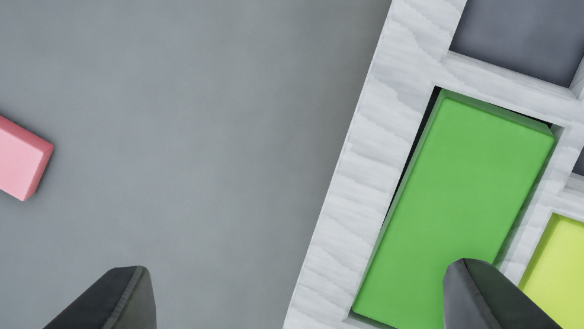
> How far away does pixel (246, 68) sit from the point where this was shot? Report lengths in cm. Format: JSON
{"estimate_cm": 20.6}
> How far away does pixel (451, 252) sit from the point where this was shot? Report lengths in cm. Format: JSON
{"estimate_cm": 12.5}
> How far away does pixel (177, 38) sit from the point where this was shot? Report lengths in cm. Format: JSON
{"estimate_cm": 20.6}
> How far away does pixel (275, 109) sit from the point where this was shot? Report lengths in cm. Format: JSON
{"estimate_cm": 20.9}
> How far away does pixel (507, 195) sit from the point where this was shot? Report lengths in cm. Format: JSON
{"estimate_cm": 12.0}
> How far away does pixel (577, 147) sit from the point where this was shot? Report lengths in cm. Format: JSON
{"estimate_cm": 11.4}
